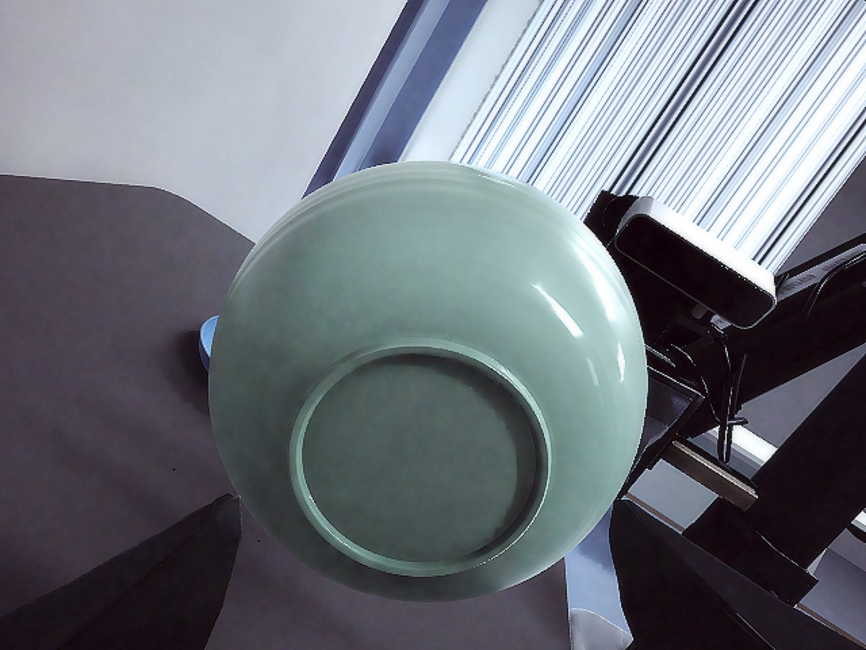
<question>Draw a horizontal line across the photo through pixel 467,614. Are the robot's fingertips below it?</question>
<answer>no</answer>
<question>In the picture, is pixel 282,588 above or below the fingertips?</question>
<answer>below</answer>
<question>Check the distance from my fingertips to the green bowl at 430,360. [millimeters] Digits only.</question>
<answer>33</answer>
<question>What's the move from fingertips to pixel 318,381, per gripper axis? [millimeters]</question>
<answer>25 left, 21 up, 20 forward</answer>
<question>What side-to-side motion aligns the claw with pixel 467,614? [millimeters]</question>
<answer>23 right</answer>
